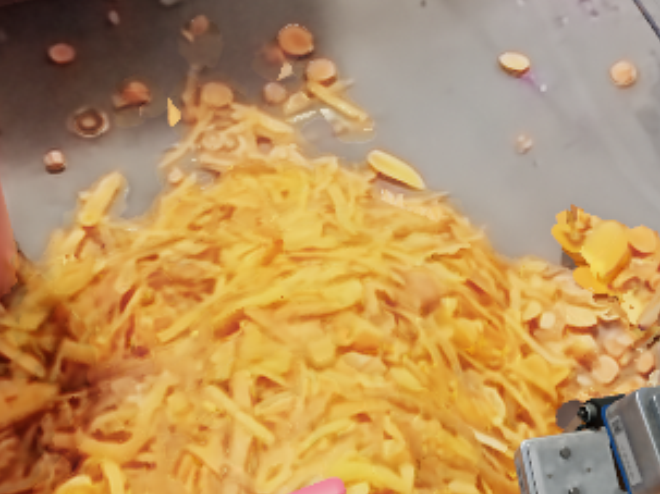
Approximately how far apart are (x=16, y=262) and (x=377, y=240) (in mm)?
347

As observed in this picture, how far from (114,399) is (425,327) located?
0.908ft

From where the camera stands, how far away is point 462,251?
1014 mm

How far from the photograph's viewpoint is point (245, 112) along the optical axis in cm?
118.3

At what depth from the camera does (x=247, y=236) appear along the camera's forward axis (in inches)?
38.35

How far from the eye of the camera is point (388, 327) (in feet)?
2.856

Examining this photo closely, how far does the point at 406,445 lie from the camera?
0.756 m

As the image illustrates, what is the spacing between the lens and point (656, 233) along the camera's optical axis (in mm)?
1121

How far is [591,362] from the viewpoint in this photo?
1.028 metres

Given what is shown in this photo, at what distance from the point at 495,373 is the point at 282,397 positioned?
0.237 meters

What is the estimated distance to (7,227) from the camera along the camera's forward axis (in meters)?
0.941

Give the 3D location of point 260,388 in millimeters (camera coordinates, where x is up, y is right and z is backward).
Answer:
(-108, -51, -766)

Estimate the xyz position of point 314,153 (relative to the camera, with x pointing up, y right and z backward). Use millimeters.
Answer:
(110, -15, -1148)

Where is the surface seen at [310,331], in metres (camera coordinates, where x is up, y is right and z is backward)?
(-0.070, -0.014, -0.821)

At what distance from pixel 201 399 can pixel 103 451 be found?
83 mm

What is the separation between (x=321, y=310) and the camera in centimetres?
83.9
